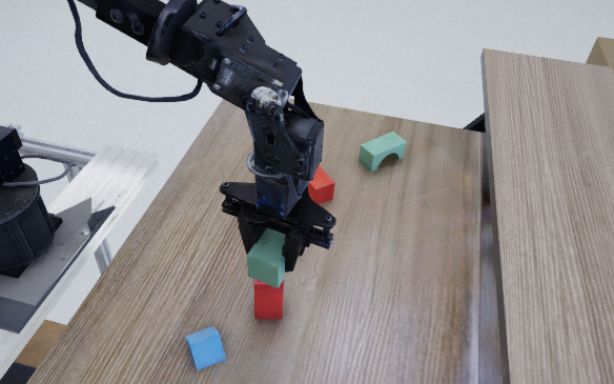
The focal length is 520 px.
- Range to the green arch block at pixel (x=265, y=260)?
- around 433 mm
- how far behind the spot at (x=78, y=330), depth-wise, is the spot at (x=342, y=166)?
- around 211 mm
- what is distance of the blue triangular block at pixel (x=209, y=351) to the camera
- around 493 mm
